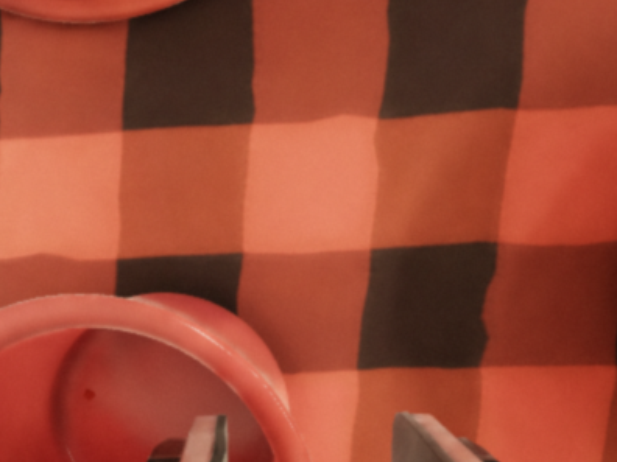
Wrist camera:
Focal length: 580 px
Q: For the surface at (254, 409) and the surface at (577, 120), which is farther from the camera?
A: surface at (577, 120)
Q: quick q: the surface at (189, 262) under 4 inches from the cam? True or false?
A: false
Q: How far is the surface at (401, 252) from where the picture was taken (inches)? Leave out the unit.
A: 7
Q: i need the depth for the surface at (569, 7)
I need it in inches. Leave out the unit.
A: 8
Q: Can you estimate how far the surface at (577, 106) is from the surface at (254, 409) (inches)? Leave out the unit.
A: 6
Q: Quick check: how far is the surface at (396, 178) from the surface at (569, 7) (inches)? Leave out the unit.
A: 3
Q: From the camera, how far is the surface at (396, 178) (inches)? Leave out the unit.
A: 7
